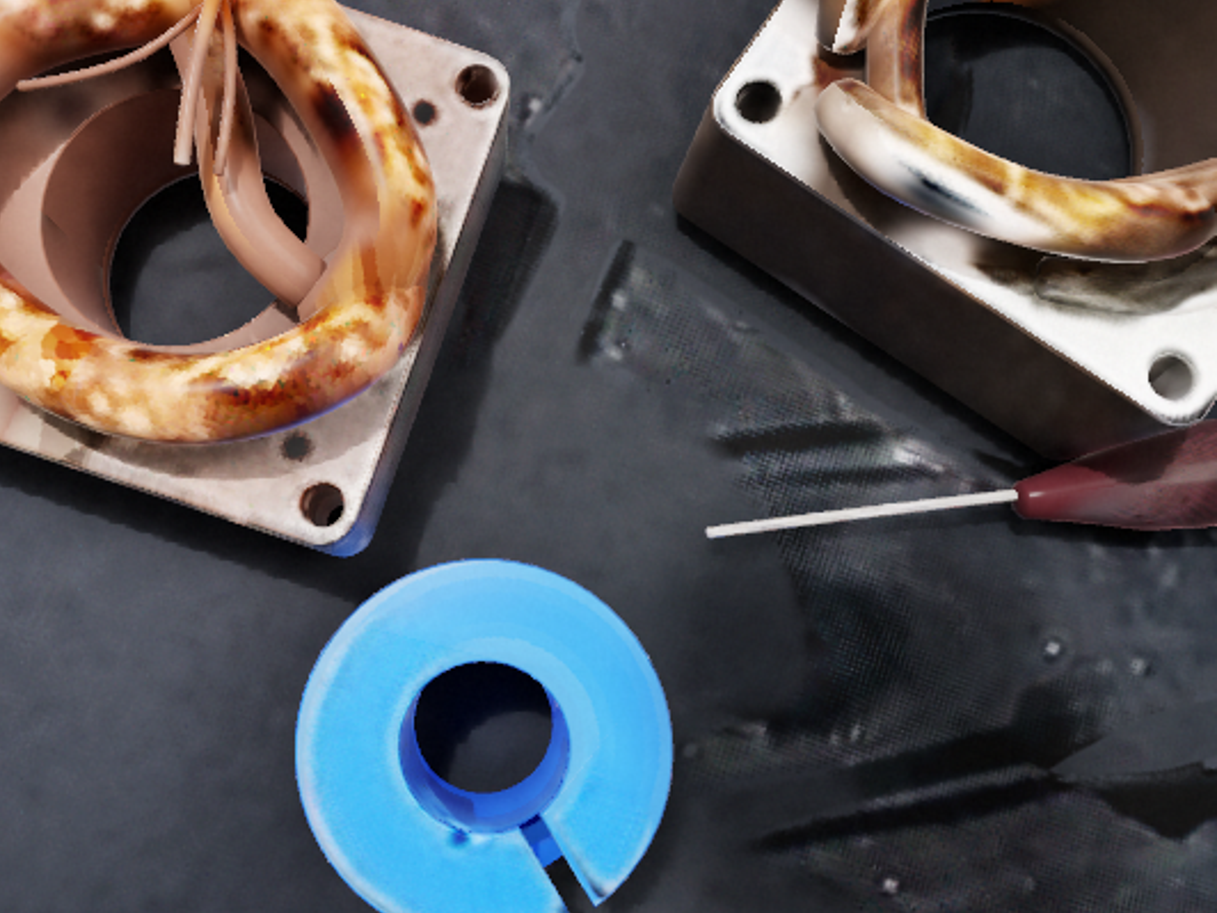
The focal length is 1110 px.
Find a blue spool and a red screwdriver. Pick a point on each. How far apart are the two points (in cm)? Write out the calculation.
Blue spool: at (605, 829), depth ≈ 14.6 cm
Red screwdriver: at (1183, 483), depth ≈ 16.9 cm
Difference across the image ≈ 10.2 cm
Depth difference = 16.9 − 14.6 = 2.3 cm
Distance = √(difference across the image² + depth difference²) = √(10.2² + 2.3²) = 10.5 cm
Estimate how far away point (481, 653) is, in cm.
14.8
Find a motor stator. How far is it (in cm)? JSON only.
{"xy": [14, 335], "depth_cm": 13.9}
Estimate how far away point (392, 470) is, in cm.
17.4
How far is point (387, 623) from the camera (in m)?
0.149
